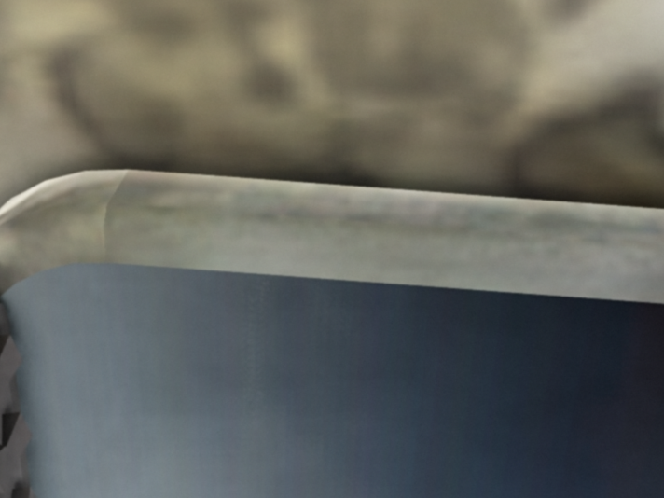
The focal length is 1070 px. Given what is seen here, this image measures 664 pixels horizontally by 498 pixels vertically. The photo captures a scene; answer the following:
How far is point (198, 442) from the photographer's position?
0.074 meters

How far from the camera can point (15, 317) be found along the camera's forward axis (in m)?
0.070

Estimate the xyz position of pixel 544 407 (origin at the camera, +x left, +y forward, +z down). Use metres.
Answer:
(-0.014, 0.071, 0.010)

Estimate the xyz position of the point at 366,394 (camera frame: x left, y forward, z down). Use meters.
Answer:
(-0.002, 0.071, 0.010)

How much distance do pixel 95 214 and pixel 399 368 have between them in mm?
22

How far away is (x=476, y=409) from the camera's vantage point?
71mm

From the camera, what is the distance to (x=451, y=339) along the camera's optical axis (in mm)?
69

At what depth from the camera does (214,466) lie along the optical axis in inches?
2.96

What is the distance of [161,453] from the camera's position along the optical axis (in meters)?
0.075

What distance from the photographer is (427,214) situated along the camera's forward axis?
0.068 m

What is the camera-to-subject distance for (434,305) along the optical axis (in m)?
0.067

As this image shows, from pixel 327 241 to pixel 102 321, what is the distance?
0.63 inches

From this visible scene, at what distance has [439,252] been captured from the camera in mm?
66

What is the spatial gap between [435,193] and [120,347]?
2.3 cm

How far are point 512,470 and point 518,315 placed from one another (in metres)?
0.013

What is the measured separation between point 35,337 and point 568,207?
0.117ft

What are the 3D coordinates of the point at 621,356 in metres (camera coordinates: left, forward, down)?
(-0.019, 0.068, 0.007)
